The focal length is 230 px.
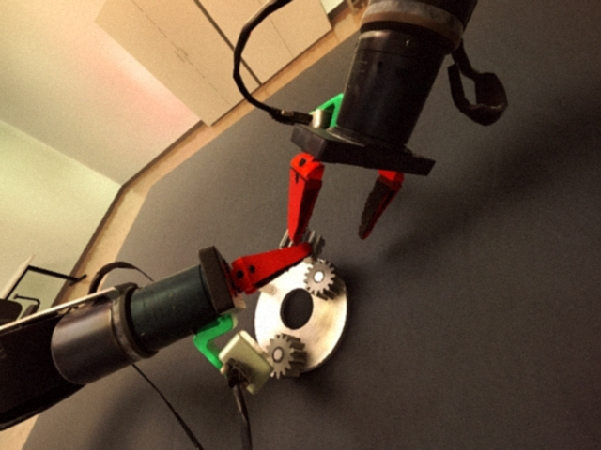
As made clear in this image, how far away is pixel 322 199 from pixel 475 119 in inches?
9.15

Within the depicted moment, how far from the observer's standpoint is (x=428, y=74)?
141 millimetres

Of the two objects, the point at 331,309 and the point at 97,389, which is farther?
the point at 97,389

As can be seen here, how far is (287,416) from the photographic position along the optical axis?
0.809 ft

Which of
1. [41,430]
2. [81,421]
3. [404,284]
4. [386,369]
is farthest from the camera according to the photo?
[41,430]

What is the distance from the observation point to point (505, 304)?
0.192 m

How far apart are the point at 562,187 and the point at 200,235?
22.80 inches

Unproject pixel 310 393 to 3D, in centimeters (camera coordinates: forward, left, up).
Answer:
(24.5, -1.0, -17.6)

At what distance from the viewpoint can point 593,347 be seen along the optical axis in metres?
0.157

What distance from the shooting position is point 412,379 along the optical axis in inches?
8.00

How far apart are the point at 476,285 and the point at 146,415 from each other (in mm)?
492

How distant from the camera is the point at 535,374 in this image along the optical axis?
0.544 ft

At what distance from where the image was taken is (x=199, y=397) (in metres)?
0.324

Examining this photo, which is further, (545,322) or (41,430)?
(41,430)

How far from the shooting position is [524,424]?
0.158 metres

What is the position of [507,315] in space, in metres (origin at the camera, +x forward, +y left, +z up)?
(0.189, -0.166, -0.073)

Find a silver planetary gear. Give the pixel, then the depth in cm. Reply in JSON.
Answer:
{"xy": [291, 368], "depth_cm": 23.6}

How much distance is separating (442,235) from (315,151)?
0.589 ft
